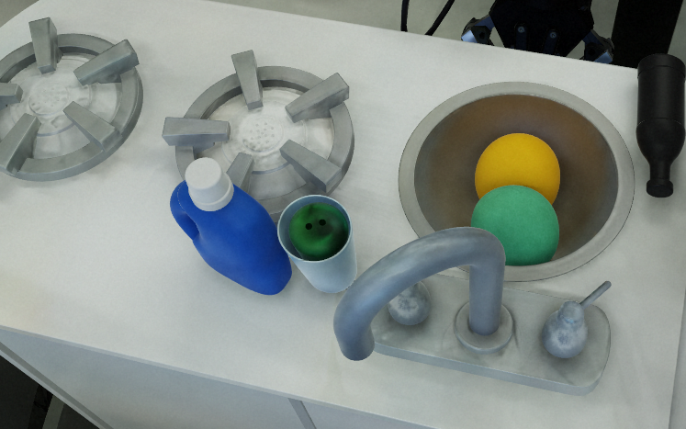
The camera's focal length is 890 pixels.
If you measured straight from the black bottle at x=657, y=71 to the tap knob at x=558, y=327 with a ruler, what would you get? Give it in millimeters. Best guess: 217mm.
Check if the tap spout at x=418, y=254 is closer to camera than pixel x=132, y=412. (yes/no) Yes
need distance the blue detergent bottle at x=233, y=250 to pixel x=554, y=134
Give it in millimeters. ~275mm
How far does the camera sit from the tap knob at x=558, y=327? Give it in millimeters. I'd estimate 522mm.
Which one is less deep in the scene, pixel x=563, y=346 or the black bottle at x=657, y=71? Pixel x=563, y=346 is in front.
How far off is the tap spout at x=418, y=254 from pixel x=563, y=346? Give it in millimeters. ~151mm
